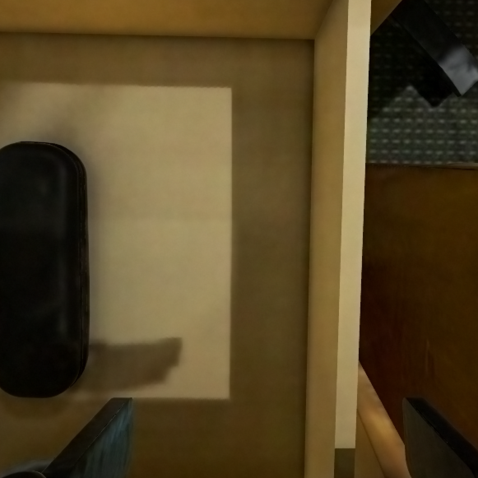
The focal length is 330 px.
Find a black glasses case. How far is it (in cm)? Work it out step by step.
Position in the image: (24, 221)
Edges: (35, 141), (42, 398)
Span in pixels = √((42 − 35)² + (398 − 141)²) = 257 px
Physical span ≈ 17.8 cm
Depth = focal length × physical span / span in pixels = 330 × 17.8 / 257 = 22.9 cm
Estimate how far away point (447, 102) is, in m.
0.80
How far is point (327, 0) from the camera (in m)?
0.20
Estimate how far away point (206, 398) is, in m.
0.27
